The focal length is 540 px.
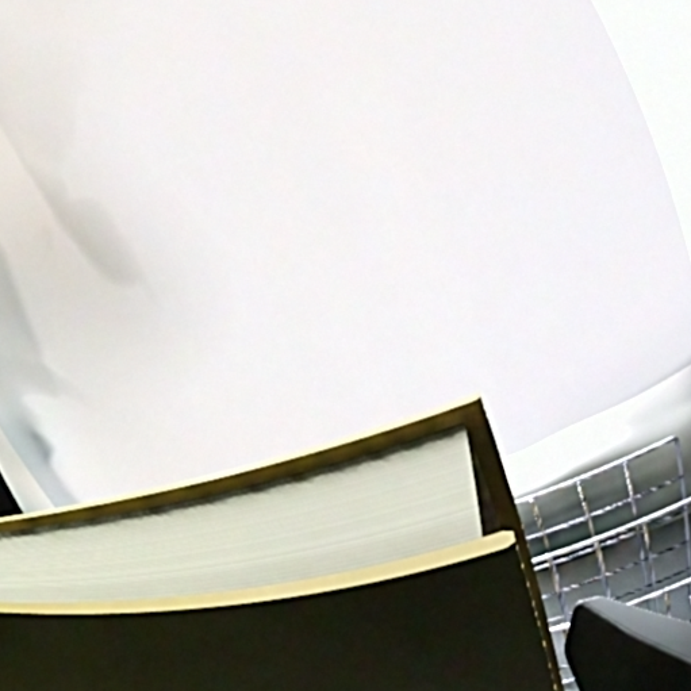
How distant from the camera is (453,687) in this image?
5.1 cm

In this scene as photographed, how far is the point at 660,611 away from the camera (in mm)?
316

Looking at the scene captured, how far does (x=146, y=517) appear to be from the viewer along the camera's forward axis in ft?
0.264

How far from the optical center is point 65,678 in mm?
63

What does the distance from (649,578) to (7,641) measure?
42.7 cm

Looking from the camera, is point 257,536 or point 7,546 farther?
point 7,546

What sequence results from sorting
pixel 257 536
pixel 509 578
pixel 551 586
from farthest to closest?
pixel 551 586, pixel 257 536, pixel 509 578

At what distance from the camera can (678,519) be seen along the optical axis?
0.378 metres

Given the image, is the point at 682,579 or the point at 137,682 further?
the point at 682,579

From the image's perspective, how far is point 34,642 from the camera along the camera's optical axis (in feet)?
0.198

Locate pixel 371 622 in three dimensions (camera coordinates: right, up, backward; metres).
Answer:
(0.003, -0.027, -0.048)

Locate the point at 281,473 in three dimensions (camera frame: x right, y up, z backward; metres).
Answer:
(-0.009, -0.019, -0.077)

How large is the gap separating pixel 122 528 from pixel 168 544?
0.048ft

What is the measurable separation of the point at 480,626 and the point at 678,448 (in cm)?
28.2

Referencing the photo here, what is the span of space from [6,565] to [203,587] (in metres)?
0.050

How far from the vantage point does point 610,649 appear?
5.9cm

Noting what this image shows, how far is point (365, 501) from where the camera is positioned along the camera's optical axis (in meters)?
0.064
